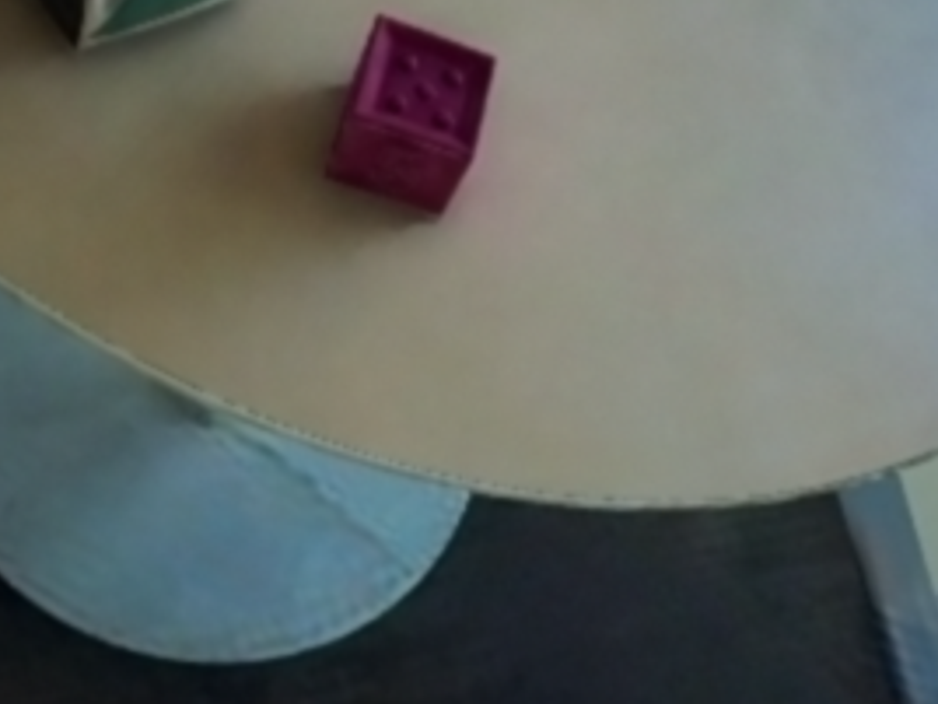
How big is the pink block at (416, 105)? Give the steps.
True size: about 7.5 cm
Opposite edges: (386, 199), (440, 35)
Size in the image = sqrt((440 - 386)^2 + (199 - 35)^2) = 173 px
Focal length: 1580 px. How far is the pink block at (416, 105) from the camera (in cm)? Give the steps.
Distance = focal length * true size / size in the image = 1580 * 7.5 / 173 = 68.5 cm
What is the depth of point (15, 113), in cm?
64.3
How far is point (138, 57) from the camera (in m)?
0.674
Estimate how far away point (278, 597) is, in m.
1.701
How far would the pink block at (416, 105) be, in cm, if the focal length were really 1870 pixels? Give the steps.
Distance = focal length * true size / size in the image = 1870 * 7.5 / 173 = 81.1 cm
